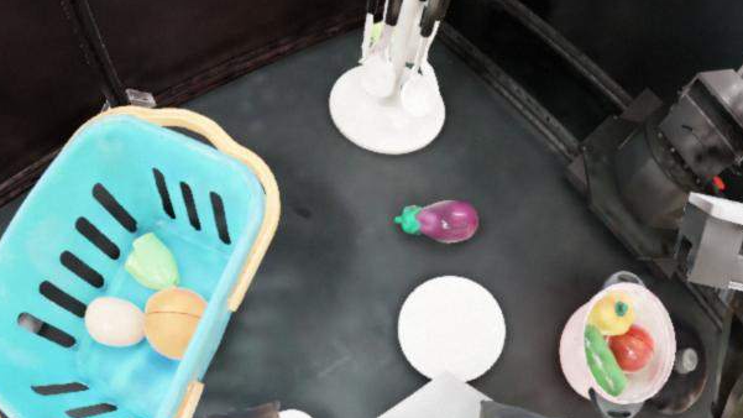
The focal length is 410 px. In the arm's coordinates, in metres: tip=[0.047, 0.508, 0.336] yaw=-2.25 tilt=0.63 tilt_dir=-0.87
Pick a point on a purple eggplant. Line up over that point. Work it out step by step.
Purple eggplant: pixel (434, 220)
Spot straight below the gripper: (343, 406)
Gap right in the image ≈ 0.076 m
Gap up in the image ≈ 0.165 m
Image right, in the arm's axes = (cos(yaw), sin(yaw)) = (cos(-2.25), sin(-2.25)) = (-0.628, -0.778)
Image up, in the arm's axes = (-sin(yaw), cos(yaw)) = (0.778, -0.628)
Move = gap right × image right + gap up × image up = 0.076 × (-0.628, -0.778) + 0.165 × (0.778, -0.628) = (0.081, -0.163) m
Target = tip + move = (0.047, 0.508) + (0.081, -0.163) = (0.128, 0.345) m
Distance to move = √(0.081² + (-0.163)²) = 0.182 m
Lined up to begin with (within 0.02 m)? 0.182 ≥ 0.02, so no
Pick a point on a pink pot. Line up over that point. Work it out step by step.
Pink pot: pixel (654, 308)
Spot straight below the gripper: (343, 406)
Gap right in the image ≈ 0.299 m
Gap up in the image ≈ 0.066 m
Image right, in the arm's axes = (cos(yaw), sin(yaw)) = (cos(-2.25), sin(-2.25)) = (-0.628, -0.778)
Image up, in the arm's axes = (-sin(yaw), cos(yaw)) = (0.778, -0.628)
Move = gap right × image right + gap up × image up = 0.299 × (-0.628, -0.778) + 0.066 × (0.778, -0.628) = (-0.136, -0.274) m
Target = tip + move = (0.047, 0.508) + (-0.136, -0.274) = (-0.089, 0.234) m
Distance to move = √((-0.136)² + (-0.274)²) = 0.306 m
Lined up to begin with (within 0.02 m)? 0.306 ≥ 0.02, so no
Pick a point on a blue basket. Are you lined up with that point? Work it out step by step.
Blue basket: pixel (204, 270)
Spot straight below the gripper: (343, 406)
Gap right in the image ≈ -0.133 m
Gap up in the image ≈ 0.111 m
Image right, in the arm's axes = (cos(yaw), sin(yaw)) = (cos(-2.25), sin(-2.25)) = (-0.628, -0.778)
Image up, in the arm's axes = (-sin(yaw), cos(yaw)) = (0.778, -0.628)
Move = gap right × image right + gap up × image up = -0.133 × (-0.628, -0.778) + 0.111 × (0.778, -0.628) = (0.170, 0.034) m
Target = tip + move = (0.047, 0.508) + (0.170, 0.034) = (0.217, 0.542) m
Distance to move = √(0.170² + 0.034²) = 0.173 m
Lined up (within 0.02 m)? 0.173 ≥ 0.02, so no
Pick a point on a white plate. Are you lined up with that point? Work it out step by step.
White plate: pixel (465, 319)
Spot straight below the gripper: (343, 406)
Gap right in the image ≈ 0.109 m
Gap up in the image ≈ 0.079 m
Image right, in the arm's axes = (cos(yaw), sin(yaw)) = (cos(-2.25), sin(-2.25)) = (-0.628, -0.778)
Image up, in the arm's axes = (-sin(yaw), cos(yaw)) = (0.778, -0.628)
Move = gap right × image right + gap up × image up = 0.109 × (-0.628, -0.778) + 0.079 × (0.778, -0.628) = (-0.007, -0.134) m
Target = tip + move = (0.047, 0.508) + (-0.007, -0.134) = (0.040, 0.374) m
Distance to move = √((-0.007)² + (-0.134)²) = 0.134 m
Lined up (within 0.02 m)? 0.134 ≥ 0.02, so no
